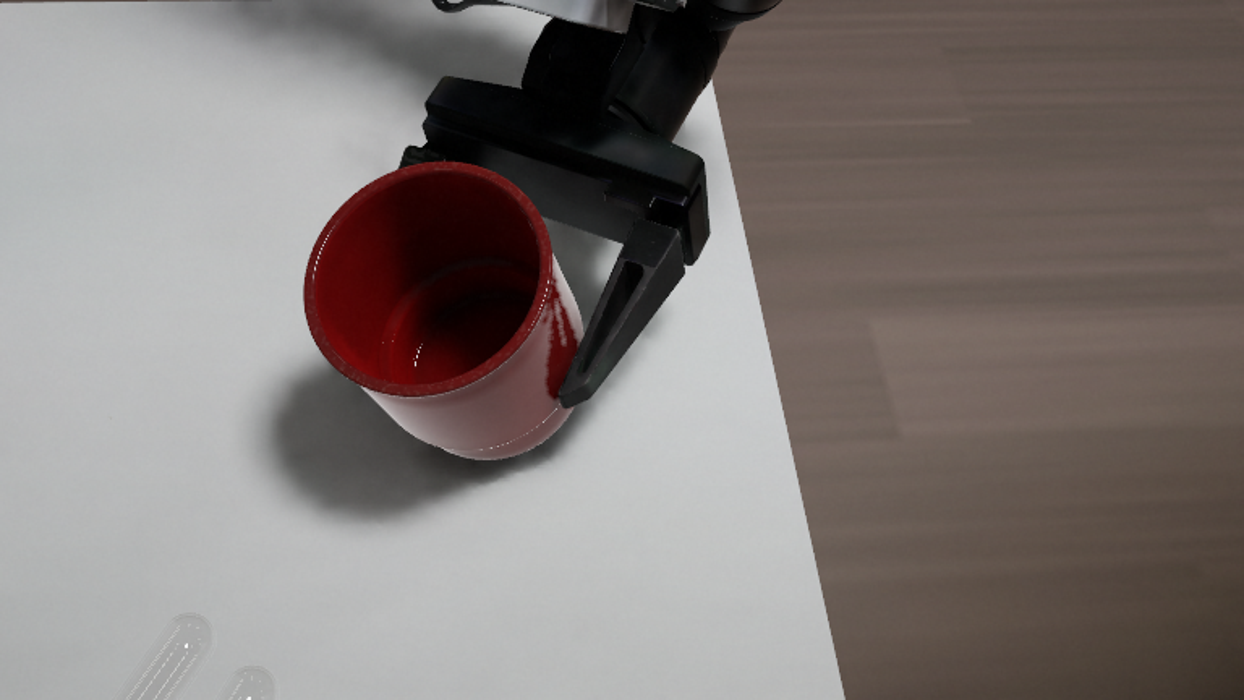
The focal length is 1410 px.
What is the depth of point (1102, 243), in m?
1.746
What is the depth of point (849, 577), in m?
1.392
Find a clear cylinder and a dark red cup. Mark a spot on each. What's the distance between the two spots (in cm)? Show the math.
Clear cylinder: at (154, 668), depth: about 43.1 cm
Dark red cup: at (467, 352), depth: about 52.5 cm
Gap in the image plane: about 12.9 cm
Depth gap = 52.5 - 43.1 = 9.4 cm
Distance = sqrt(gap in the image plane^2 + depth gap^2) = sqrt(12.9^2 + 9.4^2) = 16.0 cm
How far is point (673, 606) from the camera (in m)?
0.474
